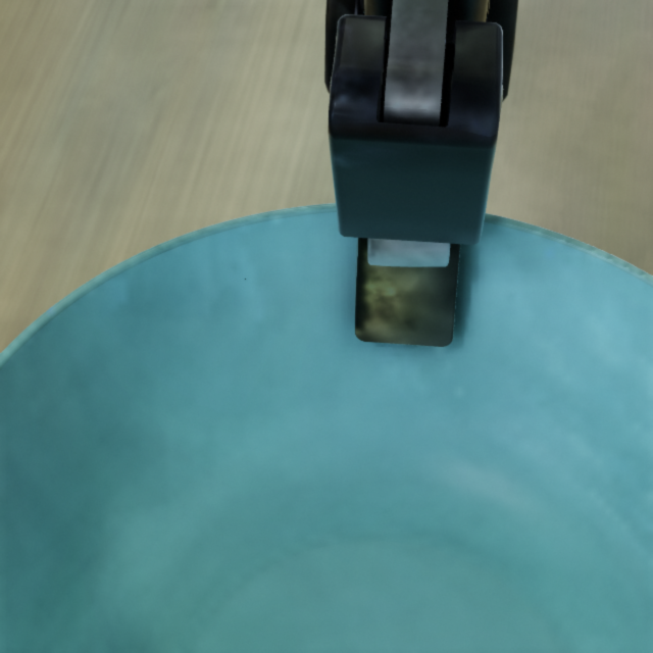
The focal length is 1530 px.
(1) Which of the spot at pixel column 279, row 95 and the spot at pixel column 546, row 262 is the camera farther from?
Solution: the spot at pixel column 279, row 95
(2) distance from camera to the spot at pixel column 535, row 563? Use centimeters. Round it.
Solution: approximately 34 centimeters
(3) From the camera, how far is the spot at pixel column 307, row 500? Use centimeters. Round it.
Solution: approximately 35 centimeters
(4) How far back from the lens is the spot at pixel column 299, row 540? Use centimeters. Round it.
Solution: approximately 35 centimeters
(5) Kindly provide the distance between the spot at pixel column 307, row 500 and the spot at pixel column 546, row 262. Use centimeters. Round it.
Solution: approximately 8 centimeters
